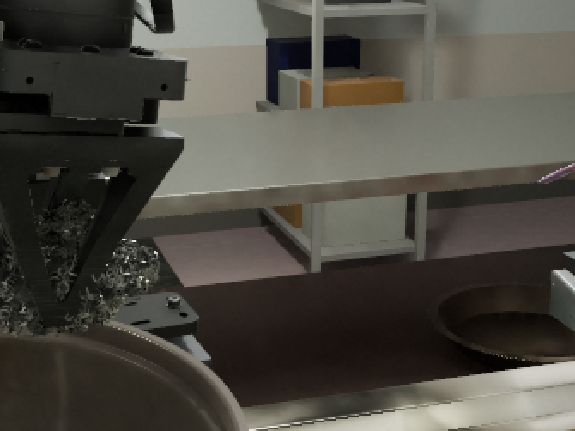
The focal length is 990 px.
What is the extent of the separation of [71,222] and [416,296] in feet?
6.232

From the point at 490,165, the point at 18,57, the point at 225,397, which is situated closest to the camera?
the point at 18,57

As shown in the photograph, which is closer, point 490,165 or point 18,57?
point 18,57

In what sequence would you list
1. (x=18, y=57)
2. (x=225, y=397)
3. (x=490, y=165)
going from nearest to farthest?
(x=18, y=57) < (x=225, y=397) < (x=490, y=165)

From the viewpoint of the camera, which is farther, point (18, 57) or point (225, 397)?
point (225, 397)

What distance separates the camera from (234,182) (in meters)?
1.662

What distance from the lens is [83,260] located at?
35.6 cm

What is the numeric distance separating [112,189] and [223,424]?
0.361ft

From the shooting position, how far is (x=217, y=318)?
2.099 metres

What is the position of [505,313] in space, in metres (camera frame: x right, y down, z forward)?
(0.466, 0.210, 2.119)

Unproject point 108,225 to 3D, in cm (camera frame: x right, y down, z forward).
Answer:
(-6.3, 0.4, 35.0)

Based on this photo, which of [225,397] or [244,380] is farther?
[244,380]

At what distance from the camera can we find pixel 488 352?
1813 mm

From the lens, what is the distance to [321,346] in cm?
196.4

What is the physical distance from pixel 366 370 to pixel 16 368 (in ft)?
4.616

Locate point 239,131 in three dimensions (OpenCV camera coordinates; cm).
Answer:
(-10.0, -17.3, 205.6)

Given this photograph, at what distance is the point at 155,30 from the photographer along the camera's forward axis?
1.221ft

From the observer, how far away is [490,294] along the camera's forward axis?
2134 mm

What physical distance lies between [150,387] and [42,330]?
0.338ft

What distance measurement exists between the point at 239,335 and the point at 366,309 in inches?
11.93

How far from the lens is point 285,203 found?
165.4 centimetres

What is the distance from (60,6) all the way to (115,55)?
0.028 metres

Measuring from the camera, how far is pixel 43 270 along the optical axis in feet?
1.139
